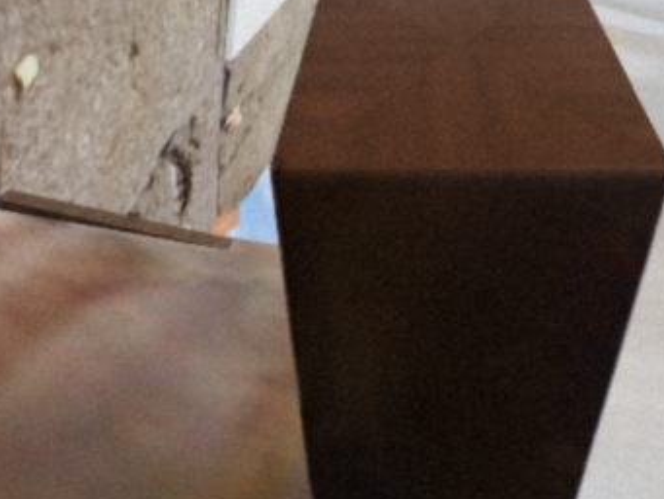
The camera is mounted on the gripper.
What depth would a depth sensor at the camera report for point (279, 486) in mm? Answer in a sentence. I'd estimate 218 mm.
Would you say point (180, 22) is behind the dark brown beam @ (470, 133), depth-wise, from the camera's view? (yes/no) yes
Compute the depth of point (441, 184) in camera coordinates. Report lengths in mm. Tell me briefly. Maybe 69 mm.
